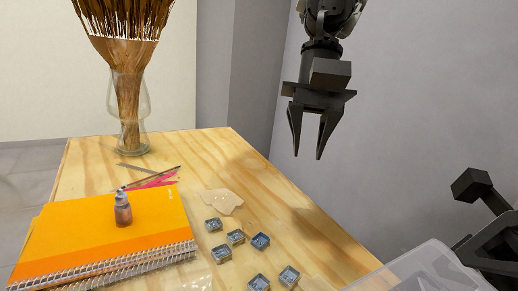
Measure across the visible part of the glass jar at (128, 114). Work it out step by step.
Real size ~ 18.8 cm
Opposite edges: (128, 70), (128, 155)
Size in the image = 155 - 70 = 85 px
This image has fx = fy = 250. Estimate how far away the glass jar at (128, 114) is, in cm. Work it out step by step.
Distance from the camera = focal length * real size / size in the image = 250 * 18.8 / 85 = 55.3 cm
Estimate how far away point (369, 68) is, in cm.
142.2
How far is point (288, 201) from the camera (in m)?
0.493
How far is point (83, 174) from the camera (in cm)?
49.5
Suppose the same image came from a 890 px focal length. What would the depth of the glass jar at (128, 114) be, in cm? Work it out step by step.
Distance from the camera = focal length * real size / size in the image = 890 * 18.8 / 85 = 196.8 cm
